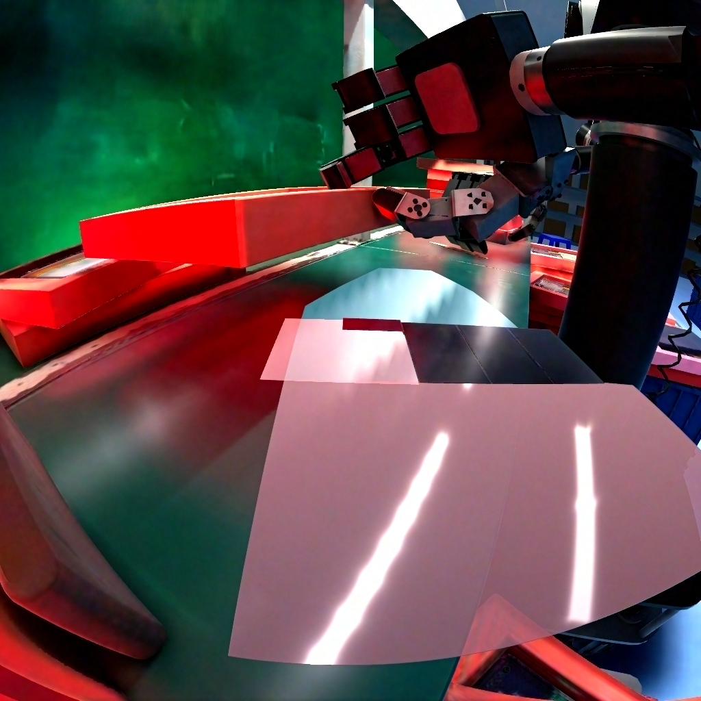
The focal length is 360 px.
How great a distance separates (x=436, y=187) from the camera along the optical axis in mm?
1114

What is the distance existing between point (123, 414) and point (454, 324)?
29.5cm

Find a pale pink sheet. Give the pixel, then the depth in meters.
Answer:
[500, 561], 0.127 meters

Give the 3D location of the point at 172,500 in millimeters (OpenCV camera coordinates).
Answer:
(-86, 72, 151)

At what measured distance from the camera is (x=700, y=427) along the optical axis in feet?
2.19

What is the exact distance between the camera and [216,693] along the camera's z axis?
7.6 centimetres

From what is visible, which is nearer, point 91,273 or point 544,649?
point 544,649

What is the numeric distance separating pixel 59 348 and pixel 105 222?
144 mm

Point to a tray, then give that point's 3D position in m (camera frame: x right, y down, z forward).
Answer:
(281, 222), at (-0.038, -0.070, 0.190)

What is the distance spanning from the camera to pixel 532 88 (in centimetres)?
15.3

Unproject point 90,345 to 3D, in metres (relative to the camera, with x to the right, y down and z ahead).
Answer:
(-0.243, -0.005, 0.281)

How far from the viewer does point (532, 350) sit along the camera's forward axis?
0.991 feet

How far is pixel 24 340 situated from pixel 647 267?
0.69m

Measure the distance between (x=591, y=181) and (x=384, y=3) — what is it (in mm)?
1191

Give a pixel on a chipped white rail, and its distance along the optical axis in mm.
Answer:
(21, 391), 207 mm

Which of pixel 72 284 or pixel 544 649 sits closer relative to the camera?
pixel 544 649

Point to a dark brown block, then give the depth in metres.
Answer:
[40, 547], 0.057 metres

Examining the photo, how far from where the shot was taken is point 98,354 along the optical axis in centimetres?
26.9

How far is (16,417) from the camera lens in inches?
7.23

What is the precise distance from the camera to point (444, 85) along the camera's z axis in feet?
0.72

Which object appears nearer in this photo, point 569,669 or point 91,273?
point 569,669
